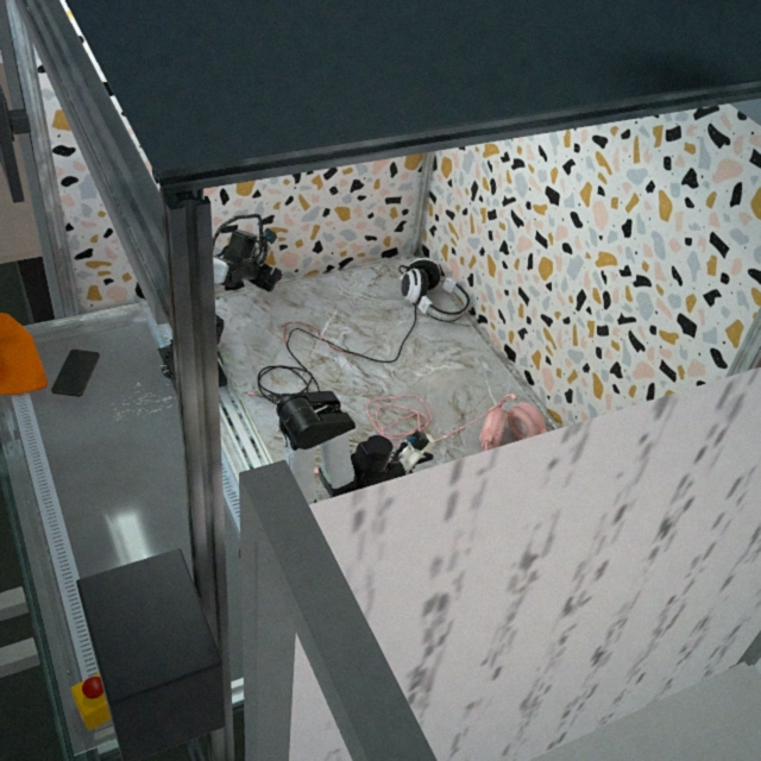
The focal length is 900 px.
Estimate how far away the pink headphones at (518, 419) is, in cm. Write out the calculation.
Actual span ≈ 15.3 cm
Endpoints: (481, 431), (540, 413)
Span in pixels = sqrt((540 - 481)^2 + (431 - 413)^2) = 62 px
Depth = focal length * actual span / span in pixels = 900 * 15.3 / 62 = 222.1 cm
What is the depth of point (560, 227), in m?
2.15
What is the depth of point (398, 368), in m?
2.40
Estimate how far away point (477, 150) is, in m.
2.38
